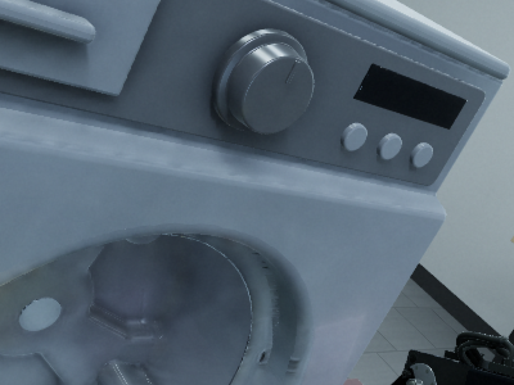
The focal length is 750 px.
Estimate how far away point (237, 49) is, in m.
0.316
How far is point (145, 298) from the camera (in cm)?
53.0
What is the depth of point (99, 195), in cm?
30.4
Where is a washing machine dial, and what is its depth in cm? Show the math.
Location: (247, 87)
Opposite edges: (225, 121), (301, 45)
Size in pixels = sqrt((301 - 225)^2 + (121 - 45)^2) = 107 px
Physical size ≈ 4.8 cm
Distance = focal length * physical size / size in pixels = 750 * 4.8 / 107 = 33.6 cm
